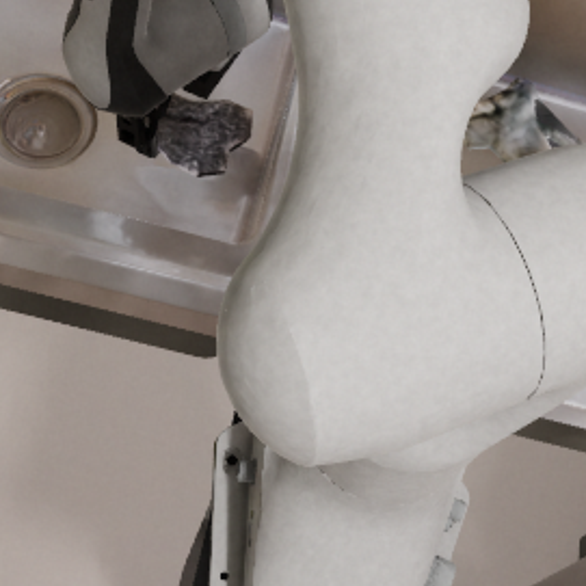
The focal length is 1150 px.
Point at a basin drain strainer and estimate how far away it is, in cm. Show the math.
Pixel: (48, 137)
Edge pixels: (0, 124), (83, 124)
Size in pixels = 83 - 0 = 83 px
Real size: about 8.5 cm
Distance from the camera = focal length * real size / size in pixels = 1150 * 8.5 / 83 = 117.8 cm
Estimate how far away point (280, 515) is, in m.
0.72
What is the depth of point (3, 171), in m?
1.17
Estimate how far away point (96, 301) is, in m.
0.88
